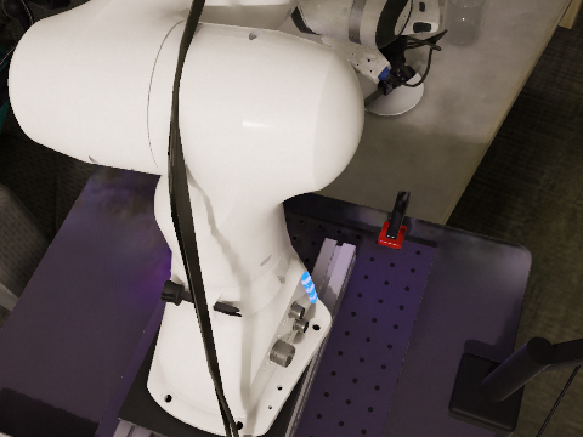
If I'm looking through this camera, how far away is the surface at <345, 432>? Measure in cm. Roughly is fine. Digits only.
73
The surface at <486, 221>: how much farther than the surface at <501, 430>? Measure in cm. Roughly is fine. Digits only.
98
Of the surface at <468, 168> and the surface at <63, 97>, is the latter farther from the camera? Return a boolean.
False
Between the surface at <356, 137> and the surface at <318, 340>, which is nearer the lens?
surface at <356, 137>
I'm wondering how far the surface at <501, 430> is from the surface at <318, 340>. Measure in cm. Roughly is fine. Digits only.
21
